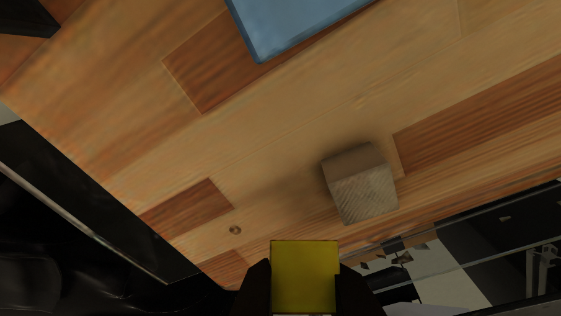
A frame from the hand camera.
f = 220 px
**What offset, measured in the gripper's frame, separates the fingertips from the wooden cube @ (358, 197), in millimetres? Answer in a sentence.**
In gripper coordinates, the offset from the fingertips to the wooden cube @ (358, 197) is 28 mm right, 27 mm up and 27 mm forward.

